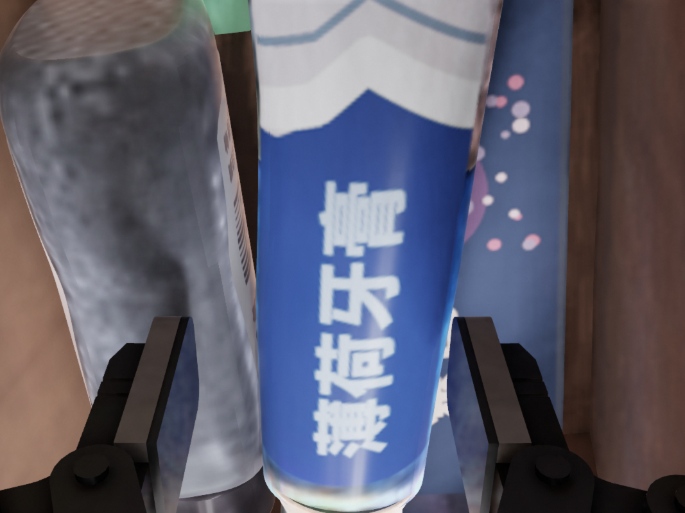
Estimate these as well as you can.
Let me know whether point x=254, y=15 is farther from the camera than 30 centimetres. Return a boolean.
false
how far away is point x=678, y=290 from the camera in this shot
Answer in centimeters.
around 14.8 centimetres
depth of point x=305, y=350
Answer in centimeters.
around 17.6 centimetres
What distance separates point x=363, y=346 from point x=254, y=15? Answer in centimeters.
around 6.7 centimetres
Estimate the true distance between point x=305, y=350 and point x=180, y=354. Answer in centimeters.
around 3.3 centimetres
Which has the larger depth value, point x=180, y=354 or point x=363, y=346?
point x=363, y=346
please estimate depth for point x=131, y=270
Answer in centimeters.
around 16.5 centimetres
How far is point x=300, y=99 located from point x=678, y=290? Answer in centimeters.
around 7.4 centimetres
